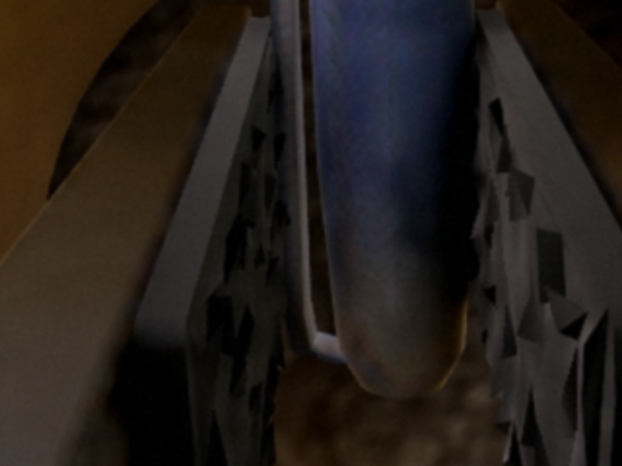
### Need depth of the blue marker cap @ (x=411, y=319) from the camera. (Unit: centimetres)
Around 8.5 cm.

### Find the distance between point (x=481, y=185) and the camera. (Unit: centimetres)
Around 8.4 cm.

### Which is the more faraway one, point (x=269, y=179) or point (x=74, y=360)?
Point (x=269, y=179).

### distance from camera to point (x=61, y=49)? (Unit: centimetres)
Around 10.9 cm.

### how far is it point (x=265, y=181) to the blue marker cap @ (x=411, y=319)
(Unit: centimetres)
Around 2.0 cm.

